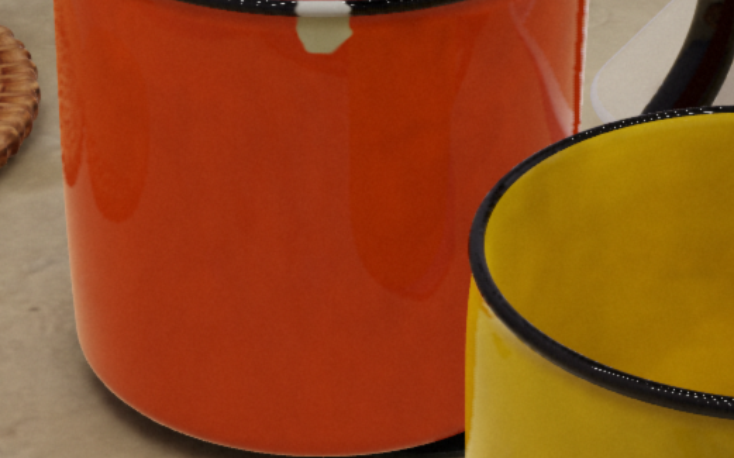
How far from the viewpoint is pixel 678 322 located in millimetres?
663

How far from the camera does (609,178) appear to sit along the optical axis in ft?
2.119

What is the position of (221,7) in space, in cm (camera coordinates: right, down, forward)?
(-2.3, -3.5, 67.8)

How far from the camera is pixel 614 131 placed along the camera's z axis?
2.112ft

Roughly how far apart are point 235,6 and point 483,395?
98 mm

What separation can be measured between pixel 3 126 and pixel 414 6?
0.160m

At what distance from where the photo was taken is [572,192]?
642 mm

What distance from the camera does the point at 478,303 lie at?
23.94 inches

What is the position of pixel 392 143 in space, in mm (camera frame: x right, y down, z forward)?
(4, -14, 689)

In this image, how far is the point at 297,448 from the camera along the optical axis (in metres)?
0.717

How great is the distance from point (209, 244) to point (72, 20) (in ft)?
0.141

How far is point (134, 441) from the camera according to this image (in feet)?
2.401

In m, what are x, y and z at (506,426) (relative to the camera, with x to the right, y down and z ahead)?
(0.020, 0.028, 0.602)

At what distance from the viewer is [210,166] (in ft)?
2.273

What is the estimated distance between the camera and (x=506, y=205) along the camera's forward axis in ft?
2.057

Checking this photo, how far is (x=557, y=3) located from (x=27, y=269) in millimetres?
132
